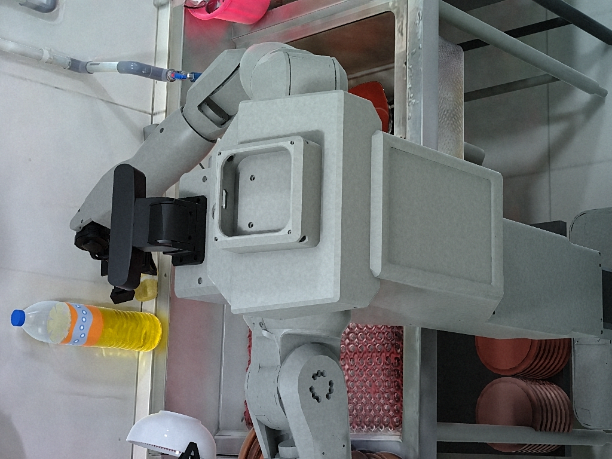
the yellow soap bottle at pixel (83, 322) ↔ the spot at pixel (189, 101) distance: 0.50 m
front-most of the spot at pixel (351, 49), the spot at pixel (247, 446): the spot at pixel (247, 446)
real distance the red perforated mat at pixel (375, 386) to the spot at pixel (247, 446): 0.27 m
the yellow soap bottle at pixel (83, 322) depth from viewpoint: 2.15 m
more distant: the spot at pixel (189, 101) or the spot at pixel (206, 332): the spot at pixel (206, 332)
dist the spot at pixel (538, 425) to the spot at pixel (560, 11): 0.99 m
